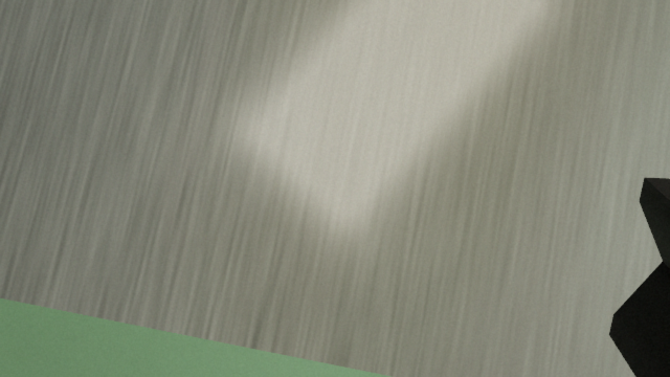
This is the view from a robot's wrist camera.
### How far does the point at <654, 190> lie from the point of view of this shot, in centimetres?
8.3

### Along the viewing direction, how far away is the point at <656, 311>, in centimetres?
8.6

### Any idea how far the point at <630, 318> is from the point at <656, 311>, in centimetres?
0.4

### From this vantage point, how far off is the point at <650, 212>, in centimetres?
8.4

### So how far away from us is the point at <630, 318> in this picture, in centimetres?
8.9

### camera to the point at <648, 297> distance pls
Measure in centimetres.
8.8

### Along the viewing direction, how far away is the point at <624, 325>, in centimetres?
9.0

